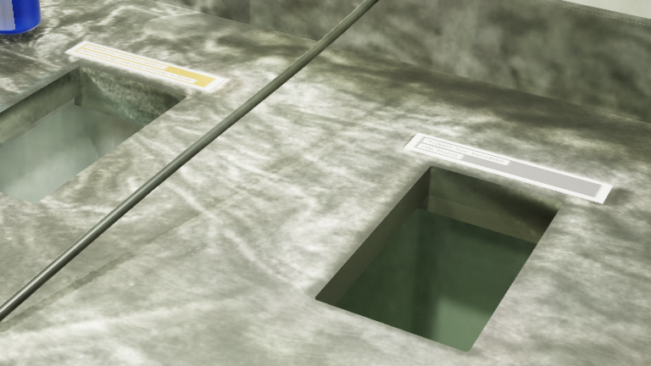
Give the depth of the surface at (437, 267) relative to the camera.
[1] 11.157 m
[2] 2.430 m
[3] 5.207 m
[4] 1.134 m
4
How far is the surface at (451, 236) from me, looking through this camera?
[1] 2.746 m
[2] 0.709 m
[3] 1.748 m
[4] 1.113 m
4
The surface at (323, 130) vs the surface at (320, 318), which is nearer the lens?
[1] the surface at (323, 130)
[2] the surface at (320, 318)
2
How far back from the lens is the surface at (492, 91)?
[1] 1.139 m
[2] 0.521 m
1
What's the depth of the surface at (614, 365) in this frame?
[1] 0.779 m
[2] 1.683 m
1
